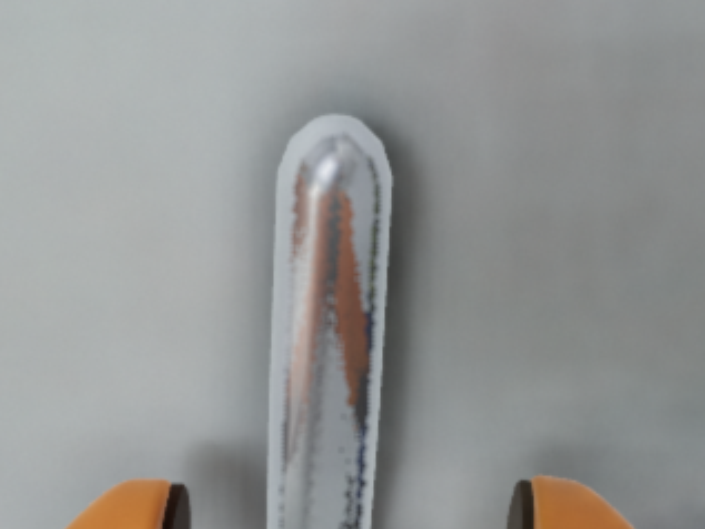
From the lens, point column 163, row 236 is about 6.1cm away.
In camera coordinates, the silver pen near column 319, row 394 has a depth of 5.8cm.
The distance from the camera to point column 510, row 212 comes out to 6.2cm.
Looking through the camera, point column 376, row 523 is about 8.3cm away.
In this image, the depth of point column 121, row 414 is roughly 7.2cm.
The estimated depth of point column 399, row 370 from the camera is 7.1cm.
The distance from the camera to point column 132, row 345 is 6.7cm.
The camera depth at point column 570, row 430 is 7.6cm.
